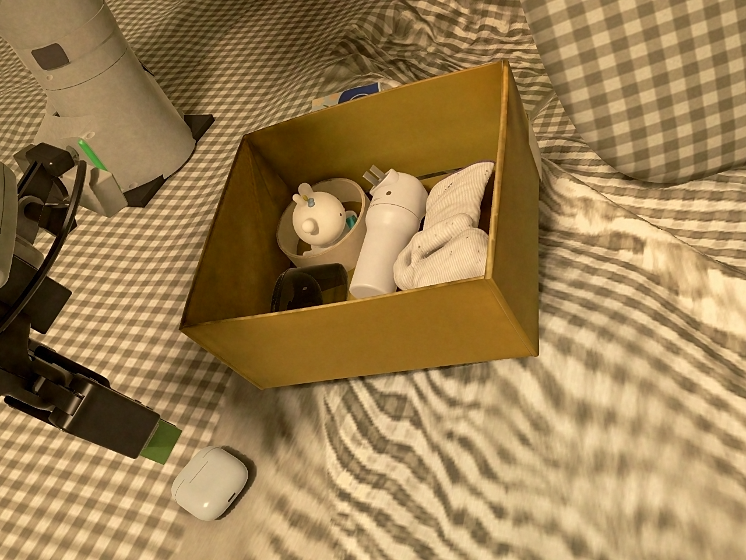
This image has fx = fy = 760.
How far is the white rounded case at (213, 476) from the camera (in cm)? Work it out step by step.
Actual span ≈ 5.0 cm
Edges: (188, 511), (230, 454)
Span in the image = √((230 − 188)² + (511 − 454)²) = 71 px
Depth = focal length × actual span / span in the image = 760 × 5.0 / 71 = 53.5 cm
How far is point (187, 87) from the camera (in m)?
1.084
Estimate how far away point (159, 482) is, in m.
0.596
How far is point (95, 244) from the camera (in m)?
0.867
